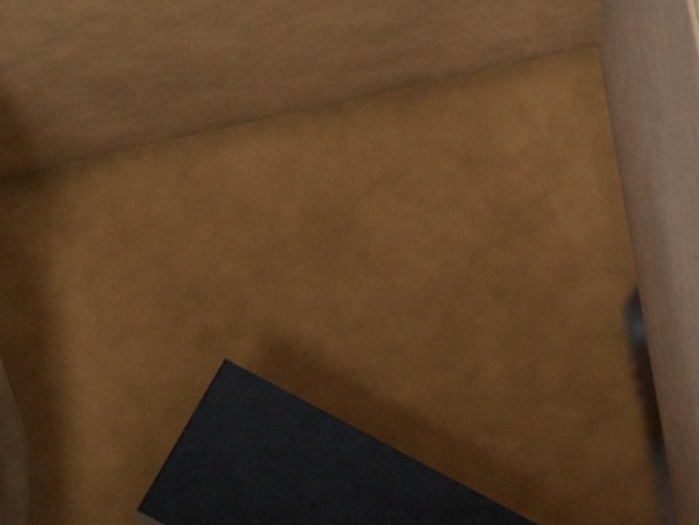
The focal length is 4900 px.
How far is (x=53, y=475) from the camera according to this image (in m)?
1.326

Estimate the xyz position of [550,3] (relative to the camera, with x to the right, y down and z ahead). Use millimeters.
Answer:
(54, -69, 1316)

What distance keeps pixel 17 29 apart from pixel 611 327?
19.5 cm

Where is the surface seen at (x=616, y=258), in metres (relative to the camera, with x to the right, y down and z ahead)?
(0.073, -0.001, 1.342)

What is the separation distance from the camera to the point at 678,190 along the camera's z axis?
118.1 cm

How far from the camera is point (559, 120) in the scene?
1.354 meters

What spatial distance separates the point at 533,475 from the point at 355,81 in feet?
0.390

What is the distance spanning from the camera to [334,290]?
4.397ft

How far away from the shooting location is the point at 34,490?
1.324 m

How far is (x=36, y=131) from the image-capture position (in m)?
1.323

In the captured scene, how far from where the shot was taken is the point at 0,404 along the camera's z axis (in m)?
1.237

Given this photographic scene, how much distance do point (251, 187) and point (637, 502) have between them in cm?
13.8

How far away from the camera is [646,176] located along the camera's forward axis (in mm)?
1261

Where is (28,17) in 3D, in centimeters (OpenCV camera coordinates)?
(-8.1, -6.2, 124.0)

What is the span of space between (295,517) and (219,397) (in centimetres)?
3.7

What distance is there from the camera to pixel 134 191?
1350mm
